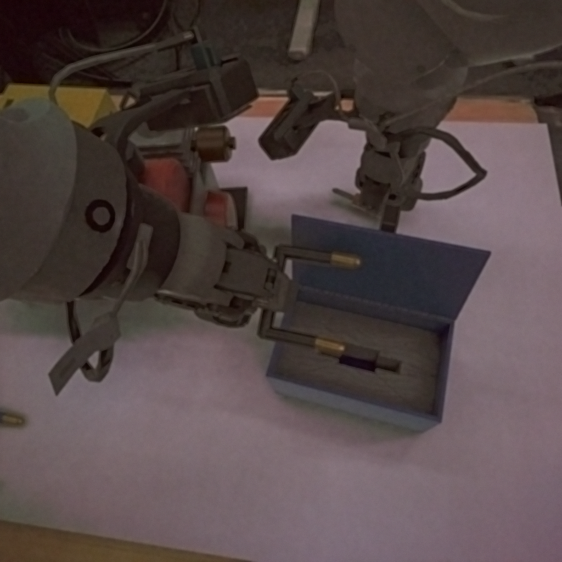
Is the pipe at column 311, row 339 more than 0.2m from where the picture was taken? yes
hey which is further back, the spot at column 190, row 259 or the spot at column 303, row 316 the spot at column 303, row 316
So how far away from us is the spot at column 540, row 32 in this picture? 0.163m
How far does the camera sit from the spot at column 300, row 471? 0.393m
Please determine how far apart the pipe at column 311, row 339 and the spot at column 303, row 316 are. 0.109m
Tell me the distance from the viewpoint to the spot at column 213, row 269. 0.209m
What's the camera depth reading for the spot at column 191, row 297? 0.230m
